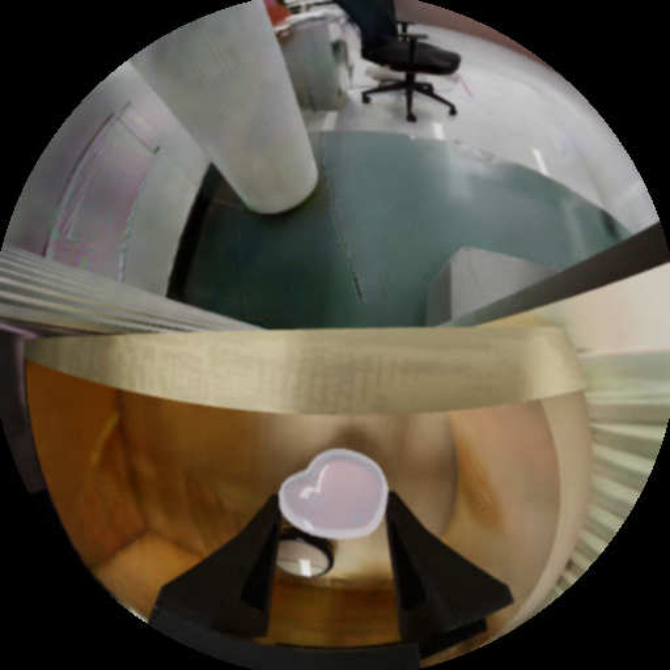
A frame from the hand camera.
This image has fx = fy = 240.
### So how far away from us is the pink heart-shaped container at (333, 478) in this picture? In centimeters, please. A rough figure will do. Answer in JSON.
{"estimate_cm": 9}

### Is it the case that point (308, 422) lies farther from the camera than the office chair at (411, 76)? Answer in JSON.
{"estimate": false}

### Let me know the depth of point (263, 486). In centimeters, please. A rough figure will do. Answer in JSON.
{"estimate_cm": 14}

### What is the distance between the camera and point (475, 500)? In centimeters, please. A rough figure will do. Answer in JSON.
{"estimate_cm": 10}

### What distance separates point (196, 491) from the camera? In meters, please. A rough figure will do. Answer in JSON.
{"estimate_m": 0.14}

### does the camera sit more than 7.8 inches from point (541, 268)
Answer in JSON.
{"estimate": true}

